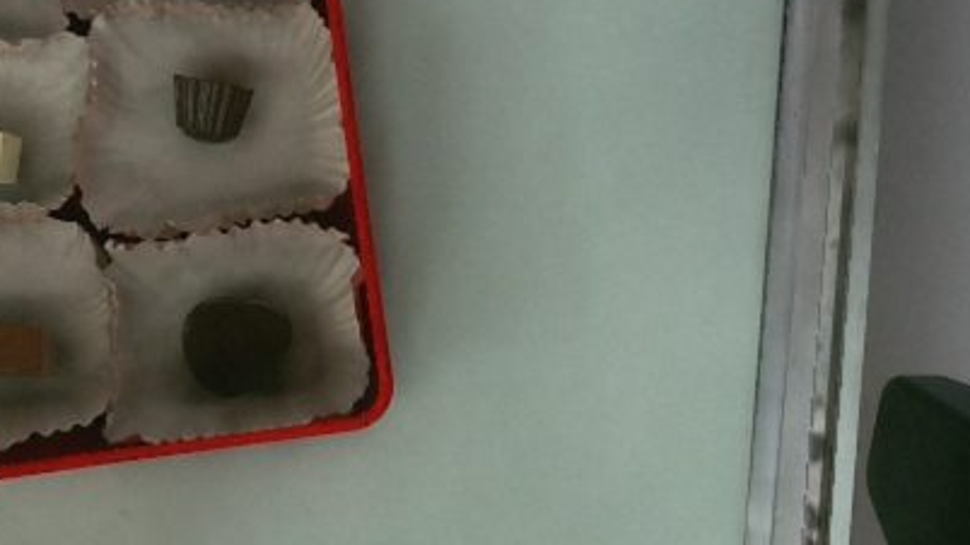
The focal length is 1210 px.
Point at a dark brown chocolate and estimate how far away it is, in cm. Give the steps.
Position in the image: (201, 116)
Edge pixels: (174, 105), (243, 118)
Size in the image = √((243 − 174)² + (118 − 105)²) = 70 px
True size ≈ 2.1 cm
Depth = focal length × true size ÷ size in the image = 1210 × 2.1 ÷ 70 = 36.3 cm
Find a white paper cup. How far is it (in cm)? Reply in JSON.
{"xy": [1, 97], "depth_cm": 38.9}
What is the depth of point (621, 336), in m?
0.39
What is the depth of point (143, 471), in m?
0.39
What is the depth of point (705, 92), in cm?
39.2
